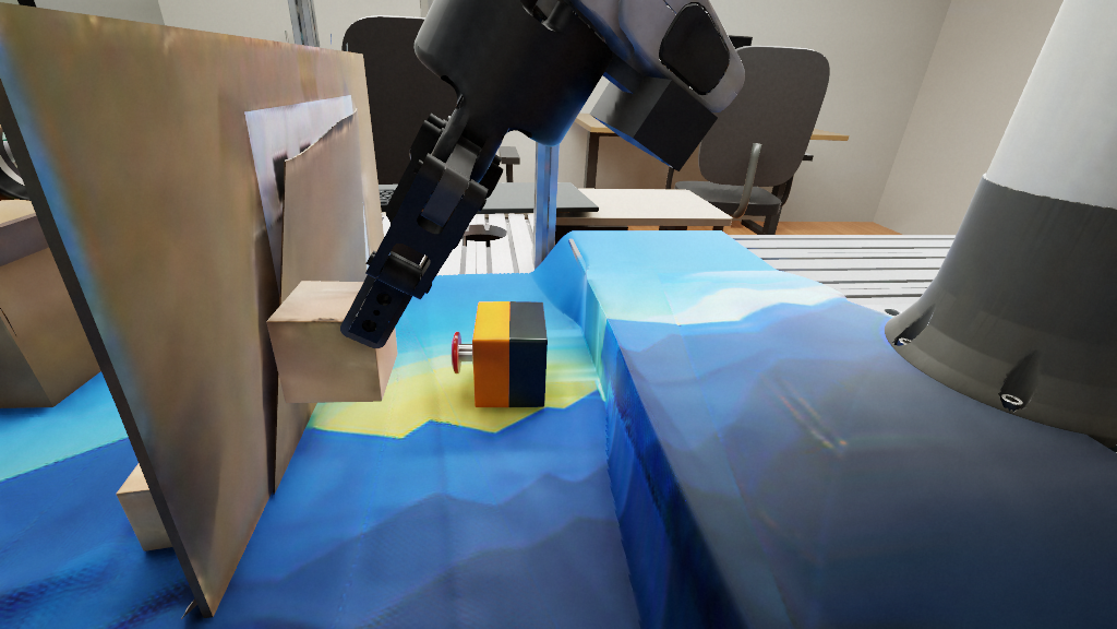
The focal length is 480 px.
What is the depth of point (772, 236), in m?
0.741
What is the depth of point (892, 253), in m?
0.695
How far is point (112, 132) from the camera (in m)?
0.192
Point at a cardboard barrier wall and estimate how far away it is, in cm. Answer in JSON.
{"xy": [268, 140], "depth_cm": 33.3}
